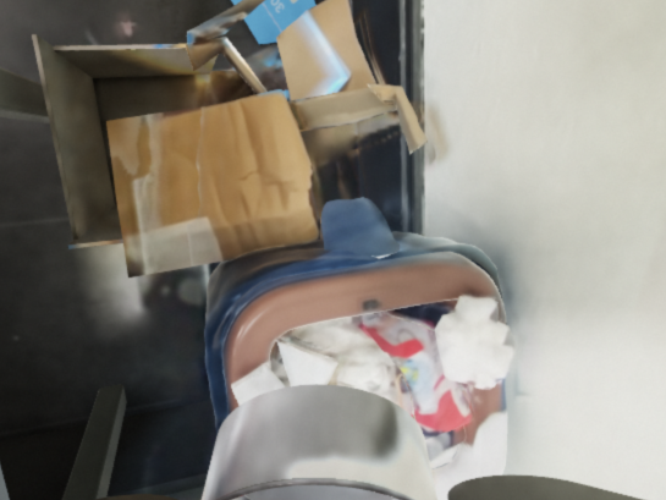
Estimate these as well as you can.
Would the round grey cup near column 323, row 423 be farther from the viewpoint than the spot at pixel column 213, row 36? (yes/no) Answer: No.
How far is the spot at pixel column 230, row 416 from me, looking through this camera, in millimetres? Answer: About 83 mm.
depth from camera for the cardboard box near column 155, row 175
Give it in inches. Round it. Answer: About 16 in.
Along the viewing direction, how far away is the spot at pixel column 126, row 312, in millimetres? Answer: About 674 mm.
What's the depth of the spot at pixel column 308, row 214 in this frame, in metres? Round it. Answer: About 0.43 m.
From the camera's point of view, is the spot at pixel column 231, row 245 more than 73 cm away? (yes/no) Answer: No.
